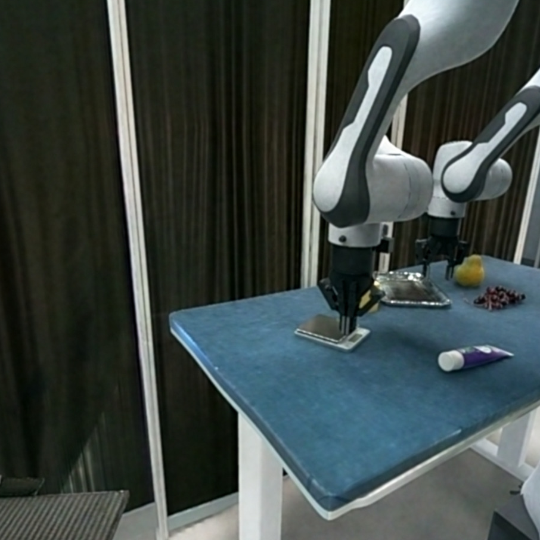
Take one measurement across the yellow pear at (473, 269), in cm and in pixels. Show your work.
True span ≈ 8.4 cm
Edge pixels: (461, 284), (481, 261)
Span in pixels = √((481 − 461)² + (284 − 261)²) = 30 px
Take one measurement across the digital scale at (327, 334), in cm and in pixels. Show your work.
True span ≈ 12.5 cm
Edge pixels: (303, 323), (361, 341)
Span in pixels = √((361 − 303)² + (341 − 323)²) = 61 px
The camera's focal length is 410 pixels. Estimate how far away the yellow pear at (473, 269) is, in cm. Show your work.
Distance from the camera = focal length × true span / span in pixels = 410 × 8.4 / 30 = 114.8 cm
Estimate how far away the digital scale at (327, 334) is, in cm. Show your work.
Distance from the camera = focal length × true span / span in pixels = 410 × 12.5 / 61 = 84.0 cm
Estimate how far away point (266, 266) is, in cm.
115.3
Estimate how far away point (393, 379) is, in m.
0.689
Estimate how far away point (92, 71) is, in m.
0.783
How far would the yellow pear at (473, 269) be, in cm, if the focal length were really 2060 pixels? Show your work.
Distance from the camera = focal length × true span / span in pixels = 2060 × 8.4 / 30 = 576.8 cm
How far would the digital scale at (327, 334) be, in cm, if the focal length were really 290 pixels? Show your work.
Distance from the camera = focal length × true span / span in pixels = 290 × 12.5 / 61 = 59.4 cm
